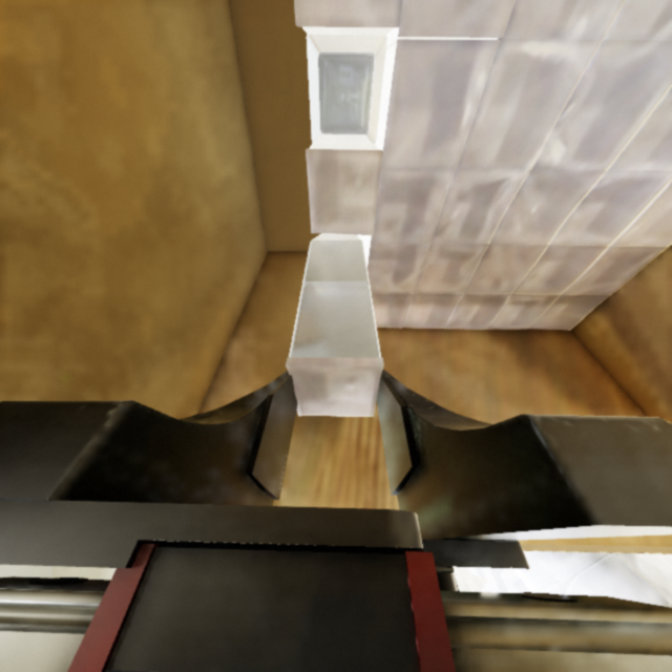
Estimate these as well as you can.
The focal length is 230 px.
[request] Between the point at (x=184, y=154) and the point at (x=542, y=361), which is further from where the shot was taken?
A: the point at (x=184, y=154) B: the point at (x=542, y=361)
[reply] B: the point at (x=542, y=361)
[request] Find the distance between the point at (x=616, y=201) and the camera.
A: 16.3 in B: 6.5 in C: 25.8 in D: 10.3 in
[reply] B: 6.5 in
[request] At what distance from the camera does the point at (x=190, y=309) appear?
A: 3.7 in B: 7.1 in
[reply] B: 7.1 in
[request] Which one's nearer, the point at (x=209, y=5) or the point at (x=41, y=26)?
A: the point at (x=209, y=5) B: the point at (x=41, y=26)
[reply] B: the point at (x=41, y=26)
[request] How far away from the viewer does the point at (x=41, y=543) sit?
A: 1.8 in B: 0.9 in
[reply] B: 0.9 in
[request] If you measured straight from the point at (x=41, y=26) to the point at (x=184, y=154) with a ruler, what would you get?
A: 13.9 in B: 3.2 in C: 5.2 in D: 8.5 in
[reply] B: 3.2 in
